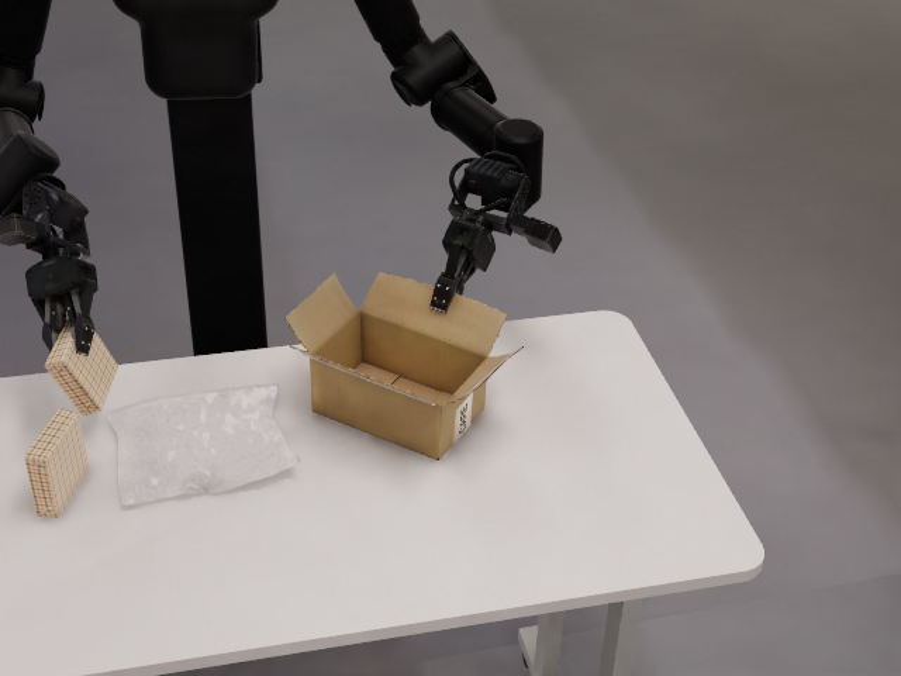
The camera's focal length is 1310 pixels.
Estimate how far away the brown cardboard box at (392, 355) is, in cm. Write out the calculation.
Real size ≈ 30.5 cm
Edges: (287, 314), (485, 391)
Apparent size = √((485 − 287)² + (391 − 314)²) = 212 px
Distance from the camera = focal length × real size / apparent size = 1310 × 30.5 / 212 = 188.5 cm
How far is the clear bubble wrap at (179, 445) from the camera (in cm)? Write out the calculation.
Real size ≈ 23.1 cm
Edges: (116, 455), (281, 431)
Apparent size = √((281 − 116)² + (455 − 431)²) = 167 px
Distance from the camera = focal length × real size / apparent size = 1310 × 23.1 / 167 = 181.2 cm
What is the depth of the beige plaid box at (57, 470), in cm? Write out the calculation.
Real size ≈ 11.7 cm
Edges: (48, 422), (65, 506)
Apparent size = √((65 − 48)² + (506 − 422)²) = 86 px
Distance from the camera = focal length × real size / apparent size = 1310 × 11.7 / 86 = 178.2 cm
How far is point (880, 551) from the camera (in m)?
2.88
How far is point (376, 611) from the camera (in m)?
1.62
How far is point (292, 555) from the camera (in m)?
1.70
